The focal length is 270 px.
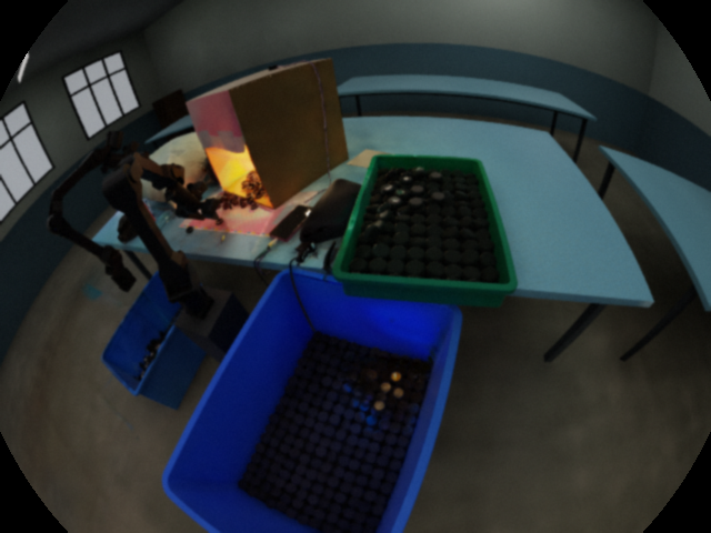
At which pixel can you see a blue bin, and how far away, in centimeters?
[250,369], 60.1 centimeters

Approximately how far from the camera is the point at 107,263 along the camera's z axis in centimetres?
63.6

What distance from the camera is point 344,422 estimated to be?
66.6 cm

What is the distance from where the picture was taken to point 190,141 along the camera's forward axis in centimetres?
106.1

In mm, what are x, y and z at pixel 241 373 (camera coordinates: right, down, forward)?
(-272, 256, 571)

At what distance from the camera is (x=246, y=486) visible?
540 mm

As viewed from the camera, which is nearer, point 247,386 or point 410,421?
point 247,386

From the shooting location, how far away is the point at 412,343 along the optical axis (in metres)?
0.722

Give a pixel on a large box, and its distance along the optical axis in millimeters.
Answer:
(241,126), 657 millimeters

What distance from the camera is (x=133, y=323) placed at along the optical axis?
1150mm

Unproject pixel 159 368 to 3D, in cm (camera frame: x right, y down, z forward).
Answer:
(-89.9, 46.6, 94.9)

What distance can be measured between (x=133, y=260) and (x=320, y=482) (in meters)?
1.645

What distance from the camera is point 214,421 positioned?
487 millimetres

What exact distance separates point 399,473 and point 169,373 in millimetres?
1101

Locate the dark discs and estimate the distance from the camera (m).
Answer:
(296, 396), 0.733 m

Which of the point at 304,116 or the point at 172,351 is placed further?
the point at 172,351

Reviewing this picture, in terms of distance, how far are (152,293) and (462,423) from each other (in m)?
1.740

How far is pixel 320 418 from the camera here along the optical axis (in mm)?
679

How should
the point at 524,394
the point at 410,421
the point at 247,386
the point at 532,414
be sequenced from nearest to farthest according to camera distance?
the point at 247,386 → the point at 410,421 → the point at 532,414 → the point at 524,394

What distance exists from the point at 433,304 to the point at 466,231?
8.32 inches
